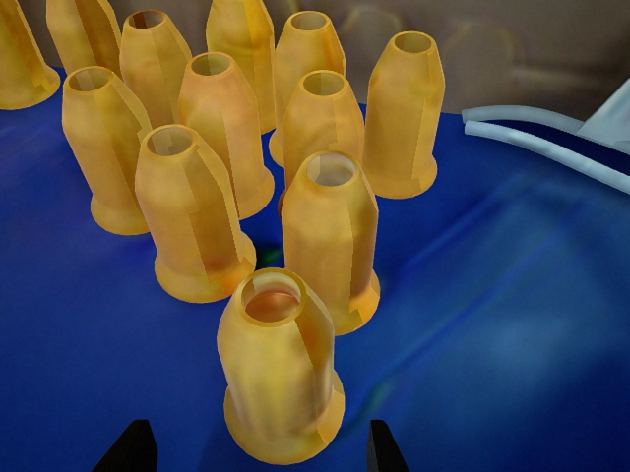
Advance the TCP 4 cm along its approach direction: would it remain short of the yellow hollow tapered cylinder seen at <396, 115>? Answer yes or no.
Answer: Yes
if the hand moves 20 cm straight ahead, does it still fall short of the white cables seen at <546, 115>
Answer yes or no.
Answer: No
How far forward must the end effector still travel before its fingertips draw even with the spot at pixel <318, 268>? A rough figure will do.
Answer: Estimated 4 cm.
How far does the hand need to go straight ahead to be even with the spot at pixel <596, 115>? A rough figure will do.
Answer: The spot at pixel <596, 115>: 12 cm.
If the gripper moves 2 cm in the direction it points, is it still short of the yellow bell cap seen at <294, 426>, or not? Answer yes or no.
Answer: No
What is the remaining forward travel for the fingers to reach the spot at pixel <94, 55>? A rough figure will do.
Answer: 15 cm or so.
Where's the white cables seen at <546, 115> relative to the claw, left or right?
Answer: Right, as far as I can tell.
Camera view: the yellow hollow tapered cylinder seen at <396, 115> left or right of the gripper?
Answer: Easy: right.
